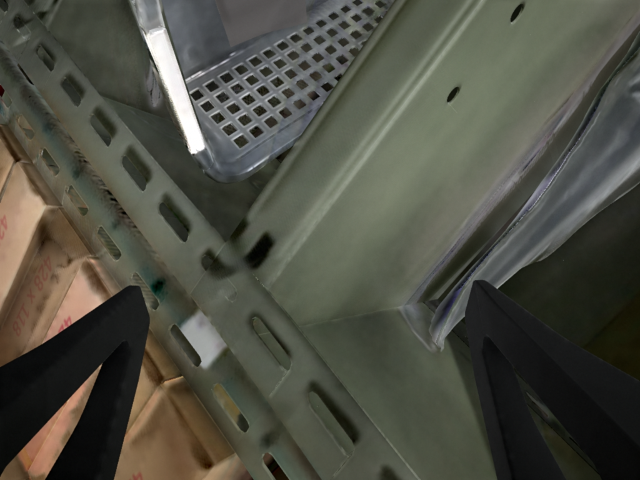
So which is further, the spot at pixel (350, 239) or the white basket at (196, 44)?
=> white basket at (196, 44)
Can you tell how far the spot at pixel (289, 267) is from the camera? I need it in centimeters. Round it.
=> 21
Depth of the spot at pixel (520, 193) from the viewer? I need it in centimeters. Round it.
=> 45
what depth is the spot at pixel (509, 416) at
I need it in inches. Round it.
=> 4
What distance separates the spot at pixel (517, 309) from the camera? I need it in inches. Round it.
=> 4
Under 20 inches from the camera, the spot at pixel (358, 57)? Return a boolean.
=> true
